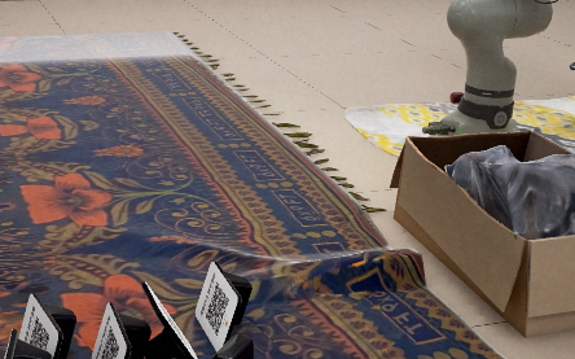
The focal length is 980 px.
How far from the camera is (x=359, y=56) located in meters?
3.336

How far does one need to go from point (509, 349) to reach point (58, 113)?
4.705 ft

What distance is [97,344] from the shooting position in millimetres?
1415

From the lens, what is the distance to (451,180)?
1.741 m

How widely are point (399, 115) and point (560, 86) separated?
699 millimetres

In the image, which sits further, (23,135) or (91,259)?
(23,135)

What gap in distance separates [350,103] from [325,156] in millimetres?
476

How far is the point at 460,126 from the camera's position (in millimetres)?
2263

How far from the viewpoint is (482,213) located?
1631 mm

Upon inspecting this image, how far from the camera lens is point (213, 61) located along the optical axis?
3147 mm

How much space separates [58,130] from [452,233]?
1108 millimetres

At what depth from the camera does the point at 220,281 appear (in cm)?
151.1

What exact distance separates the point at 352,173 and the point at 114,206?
22.83 inches

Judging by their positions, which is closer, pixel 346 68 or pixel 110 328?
pixel 110 328

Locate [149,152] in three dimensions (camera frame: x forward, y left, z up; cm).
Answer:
(229.8, 32.5, 6.4)

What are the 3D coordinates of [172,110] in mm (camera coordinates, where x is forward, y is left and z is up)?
(2618, 307, 184)

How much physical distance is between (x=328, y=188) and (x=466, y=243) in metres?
0.511

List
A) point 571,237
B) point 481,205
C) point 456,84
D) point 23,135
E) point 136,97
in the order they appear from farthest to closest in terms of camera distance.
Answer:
1. point 456,84
2. point 136,97
3. point 23,135
4. point 481,205
5. point 571,237

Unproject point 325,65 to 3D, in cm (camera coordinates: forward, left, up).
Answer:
(319.2, -12.3, 36.9)

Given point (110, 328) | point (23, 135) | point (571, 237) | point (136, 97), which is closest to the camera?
point (110, 328)

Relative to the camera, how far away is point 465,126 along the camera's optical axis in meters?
2.257

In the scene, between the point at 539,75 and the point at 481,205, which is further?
the point at 539,75

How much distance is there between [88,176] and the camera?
212.7cm
